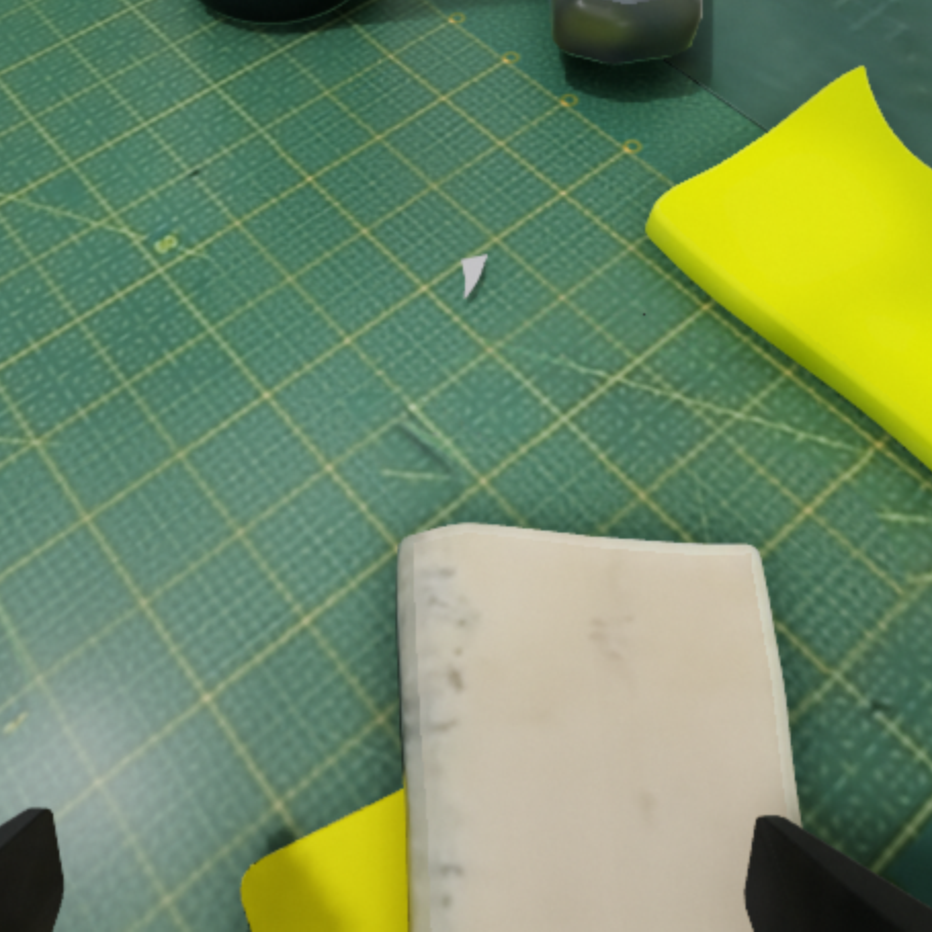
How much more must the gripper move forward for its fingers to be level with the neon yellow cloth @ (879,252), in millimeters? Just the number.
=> 124
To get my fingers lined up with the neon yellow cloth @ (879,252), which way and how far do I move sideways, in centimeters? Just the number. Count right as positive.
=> +12.1
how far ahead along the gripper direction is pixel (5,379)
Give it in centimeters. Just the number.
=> 10.8
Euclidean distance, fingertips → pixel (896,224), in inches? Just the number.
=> 7.7
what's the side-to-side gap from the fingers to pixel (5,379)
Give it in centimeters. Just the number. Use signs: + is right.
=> -9.9
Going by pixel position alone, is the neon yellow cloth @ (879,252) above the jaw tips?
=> yes
